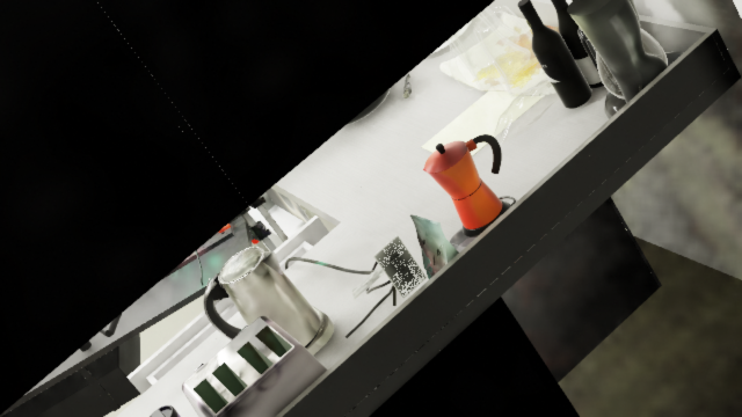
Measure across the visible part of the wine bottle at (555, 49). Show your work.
Real size ≈ 7.2 cm
Edge pixels: (538, 60), (565, 44)
Size in pixels = sqrt((565 - 538)^2 + (60 - 44)^2) = 31 px
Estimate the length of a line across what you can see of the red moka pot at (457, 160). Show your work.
Real size ≈ 18.6 cm
Edge pixels: (451, 142), (500, 211)
Size in pixels = sqrt((500 - 451)^2 + (211 - 142)^2) = 85 px
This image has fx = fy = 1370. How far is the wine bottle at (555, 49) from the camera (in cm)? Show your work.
Depth = focal length * real size / size in pixels = 1370 * 7.2 / 31 = 318.2 cm
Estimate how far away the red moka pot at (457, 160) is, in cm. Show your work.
Depth = focal length * real size / size in pixels = 1370 * 18.6 / 85 = 299.8 cm
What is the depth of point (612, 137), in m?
2.910
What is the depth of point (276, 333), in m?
2.798
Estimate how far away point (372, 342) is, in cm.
276.0
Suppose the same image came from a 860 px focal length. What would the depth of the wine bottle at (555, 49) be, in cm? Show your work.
Depth = focal length * real size / size in pixels = 860 * 7.2 / 31 = 199.7 cm
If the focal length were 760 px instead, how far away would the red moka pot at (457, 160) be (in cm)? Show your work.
Depth = focal length * real size / size in pixels = 760 * 18.6 / 85 = 166.3 cm
